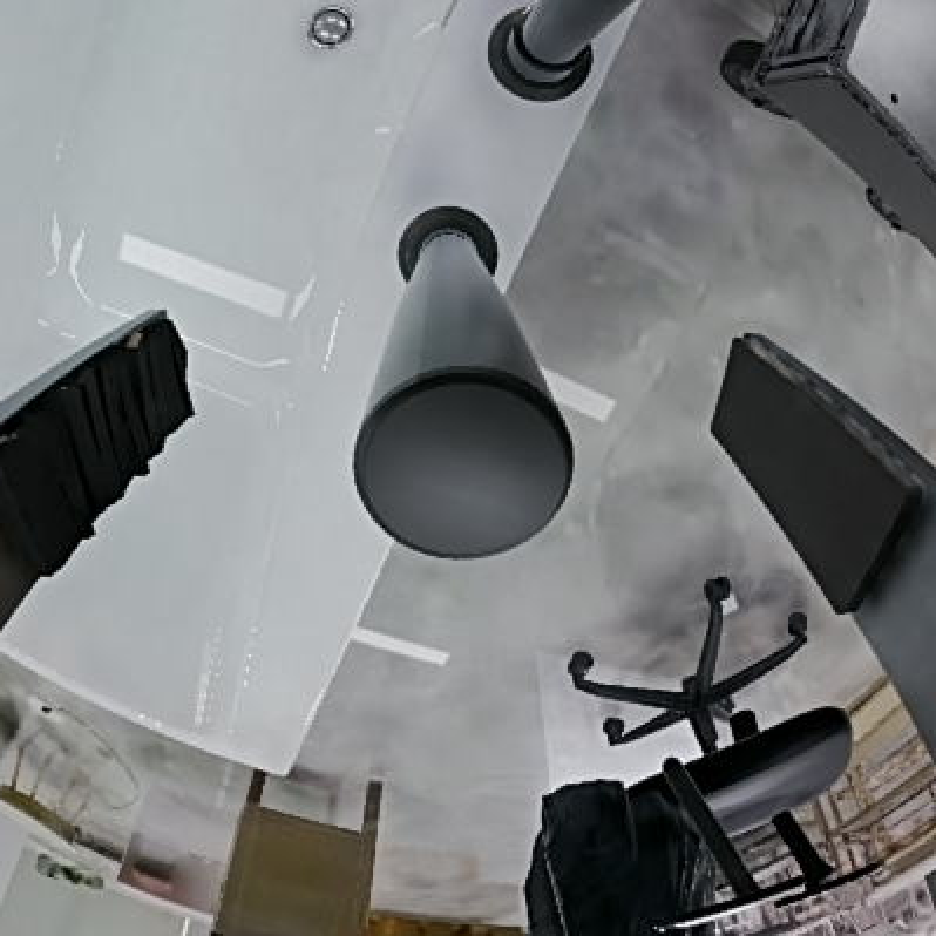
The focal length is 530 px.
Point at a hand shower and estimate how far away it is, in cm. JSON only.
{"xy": [496, 460], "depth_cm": 6.5}
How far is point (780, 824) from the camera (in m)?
0.856
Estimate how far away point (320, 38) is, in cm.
52.5
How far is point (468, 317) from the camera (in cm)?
8.0
